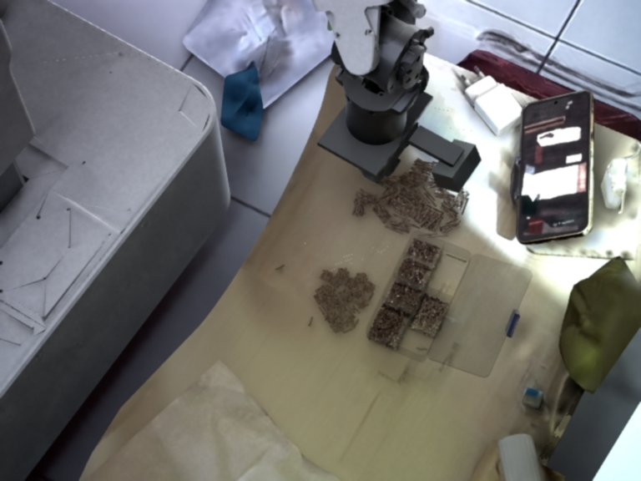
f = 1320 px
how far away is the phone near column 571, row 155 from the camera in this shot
1.29 metres
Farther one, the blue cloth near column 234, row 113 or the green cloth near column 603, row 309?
The blue cloth
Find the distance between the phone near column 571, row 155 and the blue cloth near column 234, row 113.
0.49 metres
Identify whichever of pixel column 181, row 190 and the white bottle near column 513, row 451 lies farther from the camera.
Pixel column 181, row 190
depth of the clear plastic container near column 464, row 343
1.24 metres
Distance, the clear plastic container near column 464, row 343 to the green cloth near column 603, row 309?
0.14 metres
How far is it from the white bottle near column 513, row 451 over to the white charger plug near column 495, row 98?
0.39 metres
